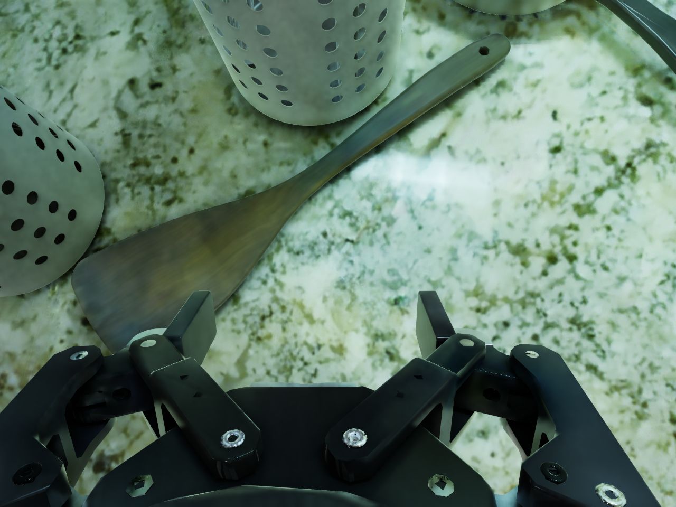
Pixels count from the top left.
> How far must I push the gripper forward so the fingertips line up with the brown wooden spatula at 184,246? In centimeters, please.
7.3 centimeters.
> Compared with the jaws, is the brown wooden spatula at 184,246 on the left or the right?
Left.
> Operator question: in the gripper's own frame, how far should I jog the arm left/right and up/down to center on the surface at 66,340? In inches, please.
Left: 6.3 inches / down: 2.2 inches.
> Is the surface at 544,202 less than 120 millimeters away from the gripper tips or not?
No.
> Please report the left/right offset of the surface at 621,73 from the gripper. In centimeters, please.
Right: 19.7 centimeters.
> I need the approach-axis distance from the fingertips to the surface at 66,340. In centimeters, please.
5.4 centimeters.
